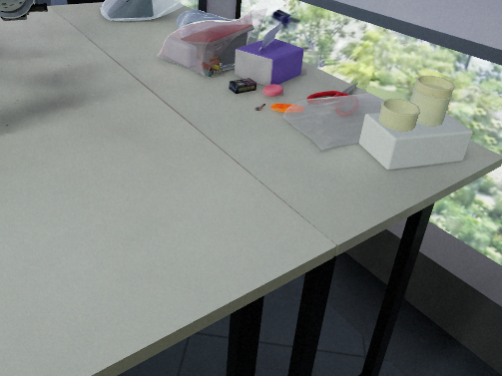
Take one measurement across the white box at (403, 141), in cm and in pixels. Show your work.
Actual size ≈ 17.2 cm
Endpoints: (359, 141), (469, 141)
Size in the image = 469 - 359 = 110 px
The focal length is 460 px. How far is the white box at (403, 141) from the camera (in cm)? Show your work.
Depth = focal length × actual size / size in the image = 460 × 17.2 / 110 = 71.9 cm
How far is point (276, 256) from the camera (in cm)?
52.8
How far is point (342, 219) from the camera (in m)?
0.597
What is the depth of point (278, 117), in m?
0.846
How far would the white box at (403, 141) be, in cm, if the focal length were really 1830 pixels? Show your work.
Depth = focal length × actual size / size in the image = 1830 × 17.2 / 110 = 286.1 cm
